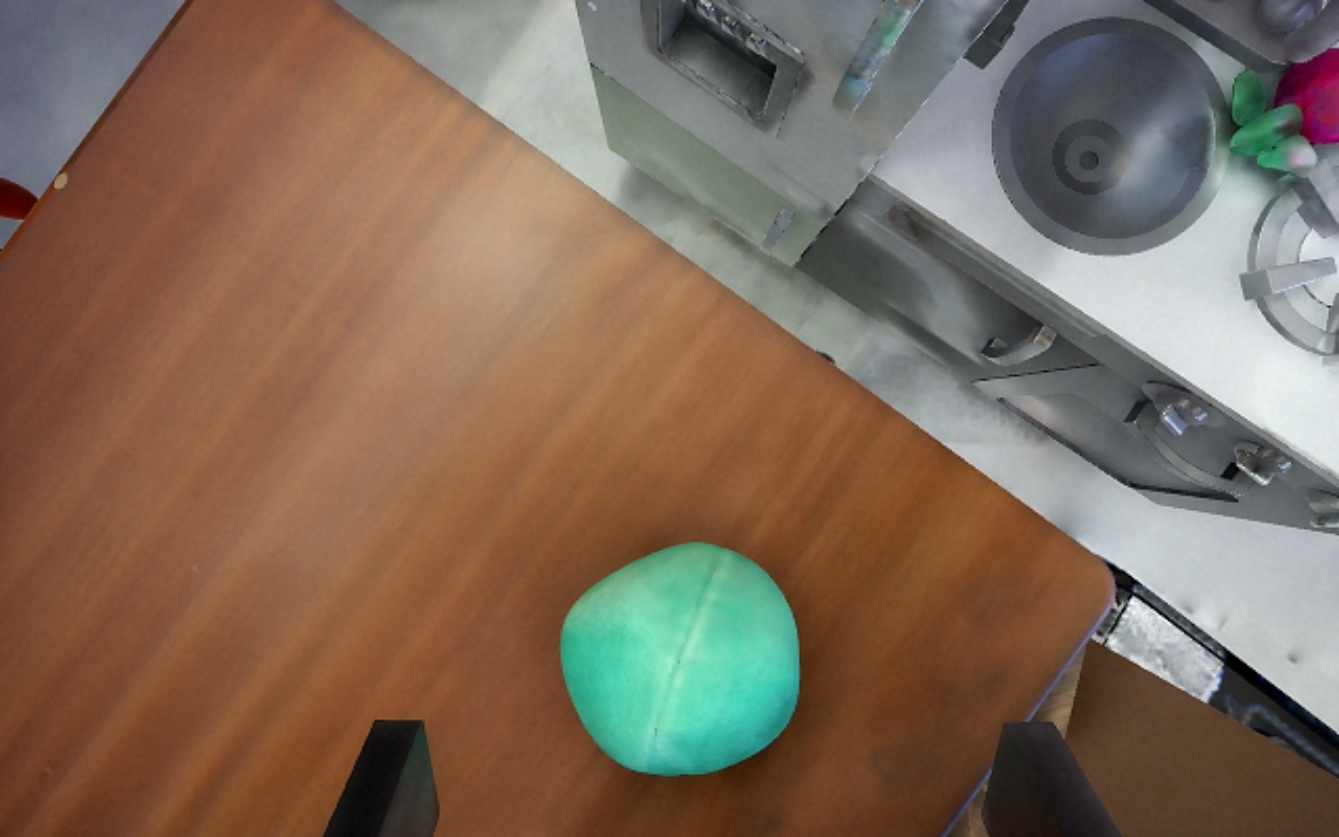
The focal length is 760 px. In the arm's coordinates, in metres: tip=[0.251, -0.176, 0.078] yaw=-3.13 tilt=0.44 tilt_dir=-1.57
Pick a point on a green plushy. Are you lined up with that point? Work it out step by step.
Green plushy: at (693, 628)
Spot straight below the gripper: (697, 621)
Error right in the image ~ -0.001 m
Error up in the image ~ -0.001 m
Image right, in the arm's axes = (cos(yaw), sin(yaw)) = (cos(-3.13), sin(-3.13)) = (-1.000, -0.012)
Image up, in the arm's axes = (-sin(yaw), cos(yaw)) = (0.012, -1.000)
Move = error right * image right + error up * image up = -0.001 * (-1.000, -0.012) + (-0.001) * (0.012, -1.000) = (0.001, 0.001) m
Target = tip + move = (0.251, -0.176) + (0.001, 0.001) = (0.252, -0.175) m
Distance to move = sqrt(0.001**2 + 0.001**2) = 0.001 m
Lined up (within 0.02 m)? 0.001 < 0.02, so yes
